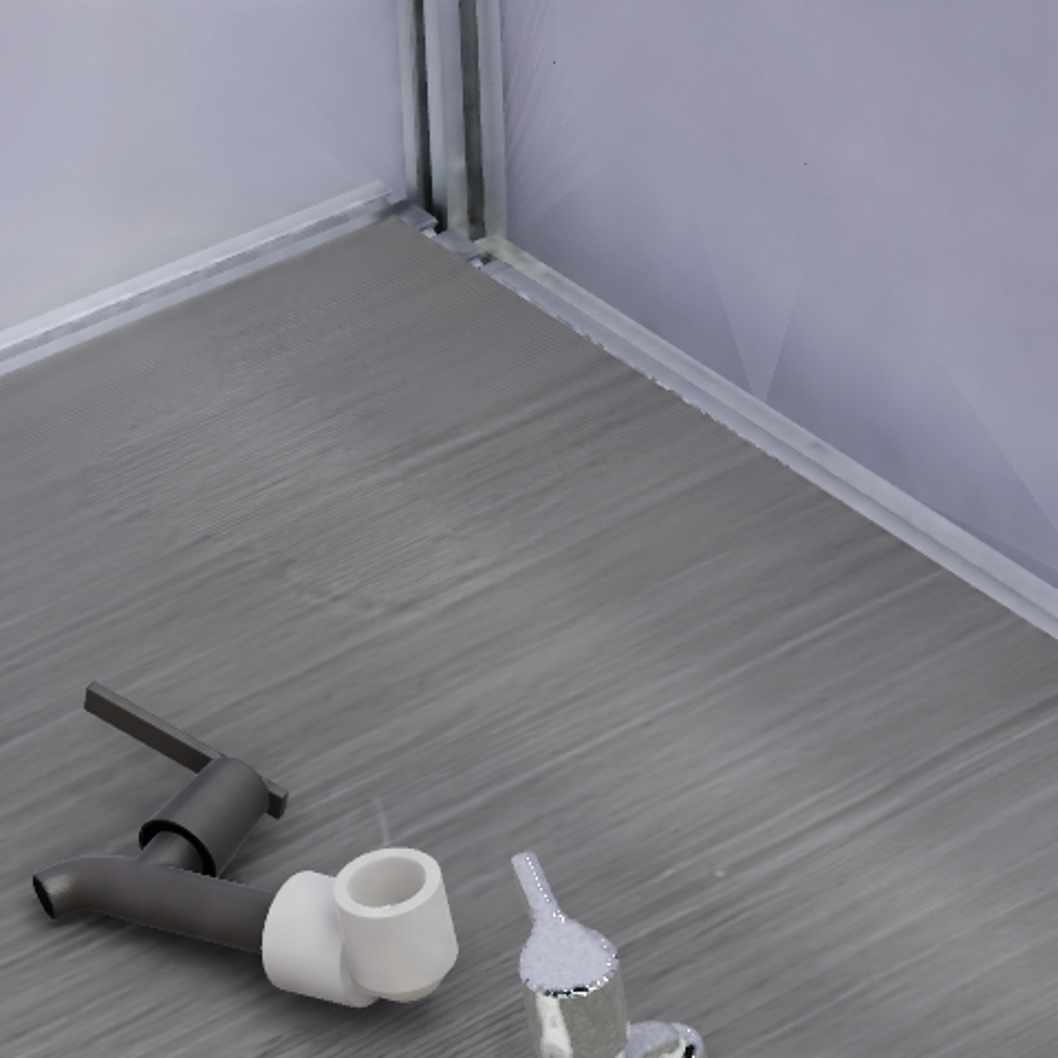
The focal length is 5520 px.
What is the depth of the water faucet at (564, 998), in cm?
167.0
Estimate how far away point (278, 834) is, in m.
1.794
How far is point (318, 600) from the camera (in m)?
1.907
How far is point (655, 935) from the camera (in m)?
1.739
